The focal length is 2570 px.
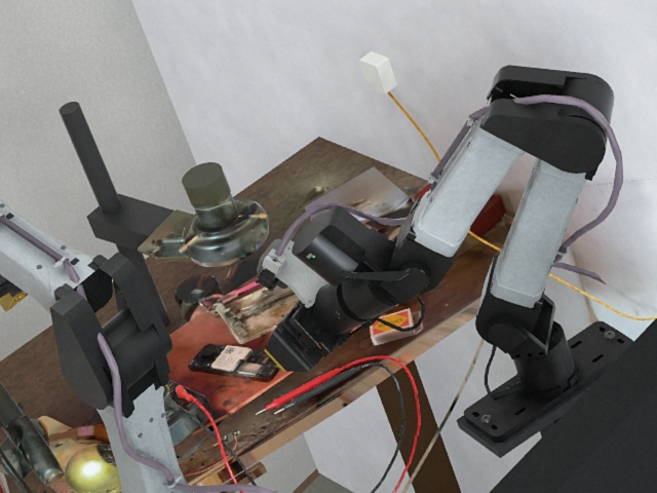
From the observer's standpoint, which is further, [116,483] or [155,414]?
[116,483]

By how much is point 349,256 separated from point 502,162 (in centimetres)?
22.2

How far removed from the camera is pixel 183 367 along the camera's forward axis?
3068mm

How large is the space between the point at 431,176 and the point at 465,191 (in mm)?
43

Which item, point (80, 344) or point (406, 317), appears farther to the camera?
point (406, 317)

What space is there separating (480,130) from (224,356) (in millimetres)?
557

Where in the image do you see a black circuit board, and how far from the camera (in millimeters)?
[234, 359], 3031 millimeters

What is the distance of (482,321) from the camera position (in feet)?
9.116

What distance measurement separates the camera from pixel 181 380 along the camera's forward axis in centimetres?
304.8

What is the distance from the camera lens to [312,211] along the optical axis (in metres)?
2.836

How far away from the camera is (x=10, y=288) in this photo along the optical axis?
269.7 cm

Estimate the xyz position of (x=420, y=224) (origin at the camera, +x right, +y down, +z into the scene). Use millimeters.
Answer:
(97, -23, 2719)

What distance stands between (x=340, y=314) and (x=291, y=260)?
0.090 metres

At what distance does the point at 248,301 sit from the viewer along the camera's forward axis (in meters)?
3.126

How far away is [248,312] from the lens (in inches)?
122.12

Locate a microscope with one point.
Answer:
[224, 221]

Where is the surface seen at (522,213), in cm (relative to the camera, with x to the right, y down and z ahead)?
(20.3, -3.5, 269.2)

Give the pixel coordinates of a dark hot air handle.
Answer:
(24, 428)

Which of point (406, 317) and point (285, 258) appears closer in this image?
point (285, 258)

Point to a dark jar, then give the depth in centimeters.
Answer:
(201, 297), 314.7 centimeters

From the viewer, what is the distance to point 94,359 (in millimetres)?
2432
